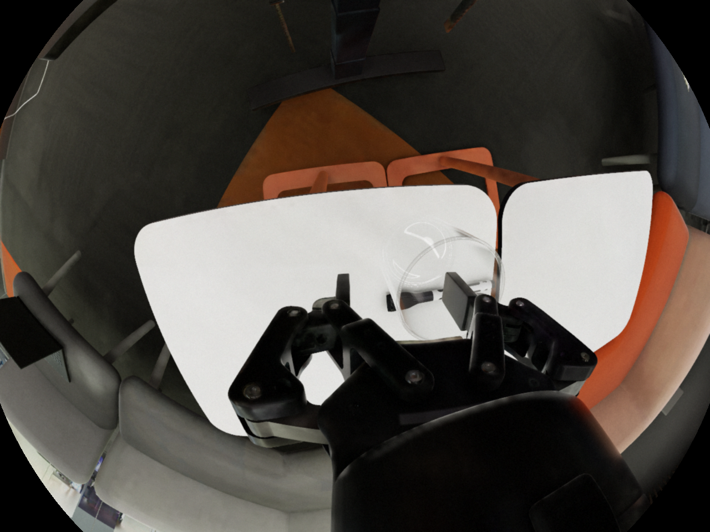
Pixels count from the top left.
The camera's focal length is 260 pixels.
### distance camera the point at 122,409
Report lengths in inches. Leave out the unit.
22.5

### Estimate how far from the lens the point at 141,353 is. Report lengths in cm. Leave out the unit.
102.1

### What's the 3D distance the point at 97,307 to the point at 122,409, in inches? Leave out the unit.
27.5

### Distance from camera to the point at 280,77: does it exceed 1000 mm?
No.

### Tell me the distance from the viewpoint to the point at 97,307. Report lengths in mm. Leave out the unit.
902

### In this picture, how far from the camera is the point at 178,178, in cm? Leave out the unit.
75.1

